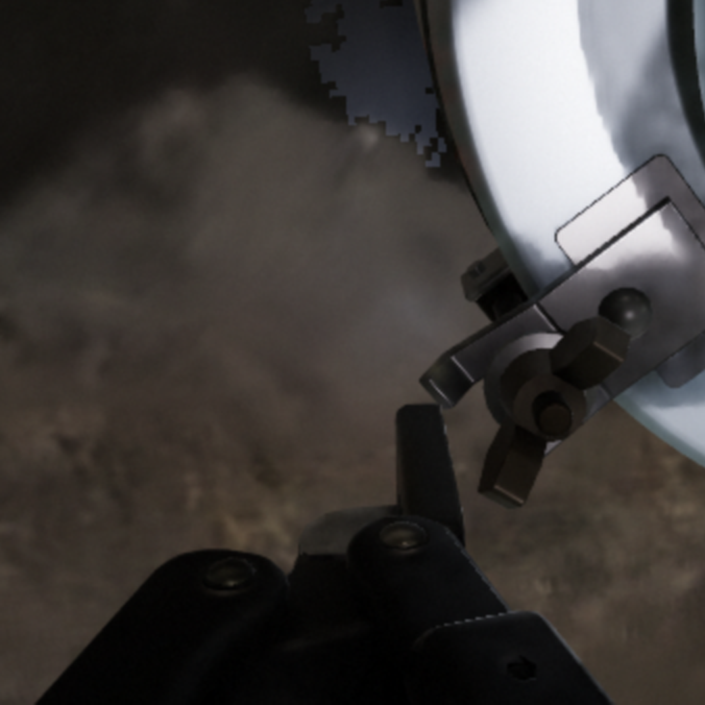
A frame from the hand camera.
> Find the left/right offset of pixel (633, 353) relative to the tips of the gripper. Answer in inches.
0.6 inches to the right
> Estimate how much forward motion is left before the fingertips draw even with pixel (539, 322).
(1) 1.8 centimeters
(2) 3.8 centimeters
2
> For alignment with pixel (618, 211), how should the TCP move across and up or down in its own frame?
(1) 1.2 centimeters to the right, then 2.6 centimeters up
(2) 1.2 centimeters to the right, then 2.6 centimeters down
1
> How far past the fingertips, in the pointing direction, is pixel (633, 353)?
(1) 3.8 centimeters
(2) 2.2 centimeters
1
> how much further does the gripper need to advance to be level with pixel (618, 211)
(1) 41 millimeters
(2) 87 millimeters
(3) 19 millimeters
1
